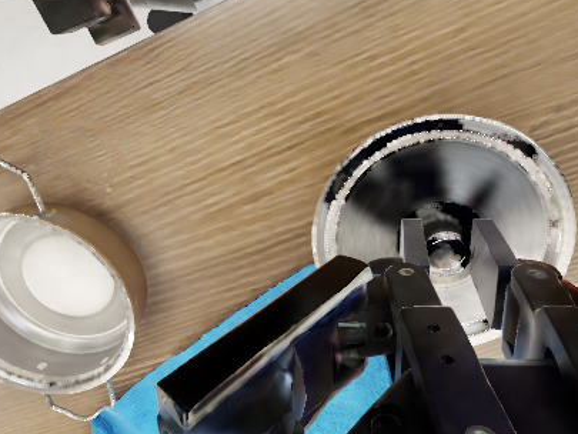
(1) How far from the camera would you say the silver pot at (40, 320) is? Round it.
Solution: roughly 27 centimetres
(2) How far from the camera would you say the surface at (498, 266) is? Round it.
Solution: roughly 13 centimetres
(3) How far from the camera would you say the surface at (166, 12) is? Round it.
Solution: roughly 81 centimetres
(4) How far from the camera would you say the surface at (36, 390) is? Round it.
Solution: roughly 25 centimetres
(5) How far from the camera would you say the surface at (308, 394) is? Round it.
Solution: roughly 11 centimetres
